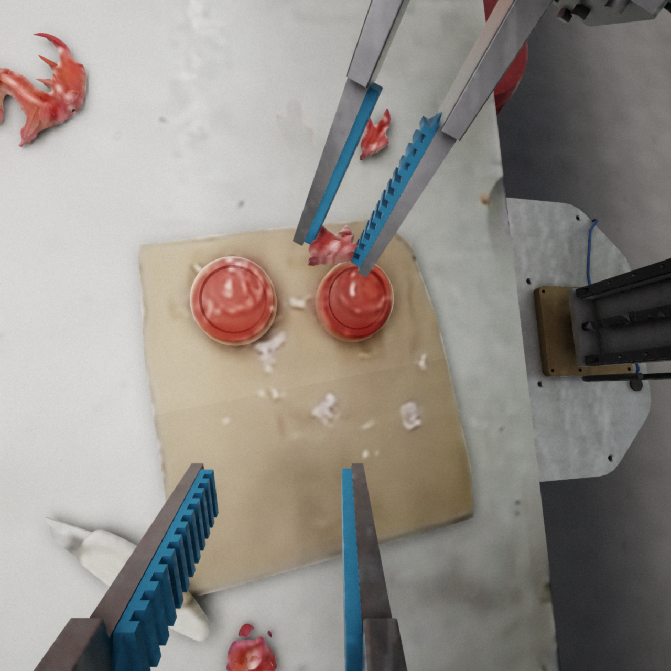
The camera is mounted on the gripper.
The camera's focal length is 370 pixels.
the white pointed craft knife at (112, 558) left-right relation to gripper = left
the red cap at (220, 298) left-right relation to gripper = left
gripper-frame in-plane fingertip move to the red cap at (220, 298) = 3.5 cm left, 4.5 cm up
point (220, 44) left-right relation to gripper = left
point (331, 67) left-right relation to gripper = right
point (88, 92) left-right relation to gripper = left
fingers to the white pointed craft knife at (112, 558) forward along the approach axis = 2.3 cm
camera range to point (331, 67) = 22.3 cm
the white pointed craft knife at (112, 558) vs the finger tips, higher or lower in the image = lower
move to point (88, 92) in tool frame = 10.9 cm left, 14.2 cm up, 12.4 cm forward
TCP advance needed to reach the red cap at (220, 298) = 7.3 cm
